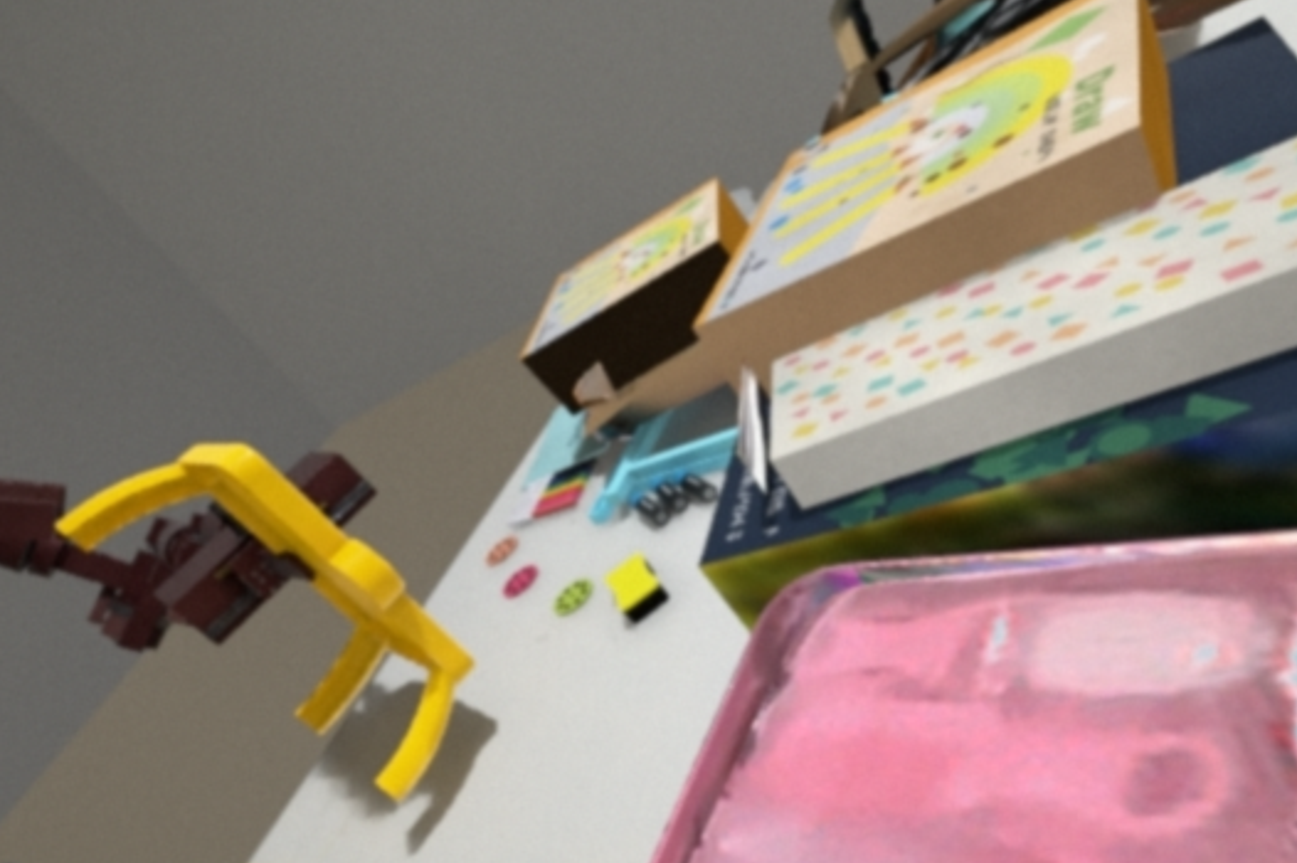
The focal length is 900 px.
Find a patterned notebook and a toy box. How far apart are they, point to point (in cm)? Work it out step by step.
Patterned notebook: at (997, 334), depth ≈ 33.8 cm
Toy box: at (960, 193), depth ≈ 37.4 cm
Gap in the image plane ≈ 6.7 cm
Depth gap = 37.4 - 33.8 = 3.6 cm
Distance = √(gap in the image plane² + depth gap²) = √(6.7² + 3.6²) = 7.6 cm
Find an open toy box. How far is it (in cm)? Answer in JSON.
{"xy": [639, 321], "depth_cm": 70.8}
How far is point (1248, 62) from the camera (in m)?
0.446
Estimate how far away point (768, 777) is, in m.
0.256
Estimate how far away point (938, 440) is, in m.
0.341
